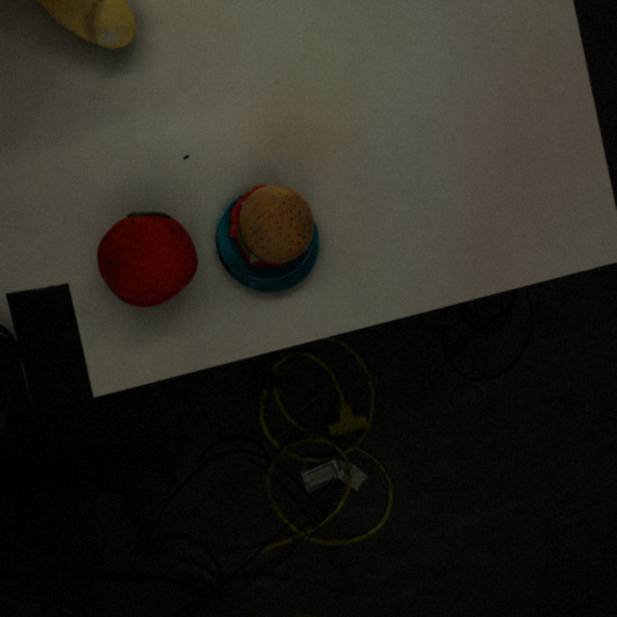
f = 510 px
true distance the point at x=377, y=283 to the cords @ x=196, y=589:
18 inches
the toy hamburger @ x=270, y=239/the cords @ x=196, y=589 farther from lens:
The cords
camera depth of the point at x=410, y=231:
21 inches
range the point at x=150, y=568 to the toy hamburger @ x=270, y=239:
43 inches
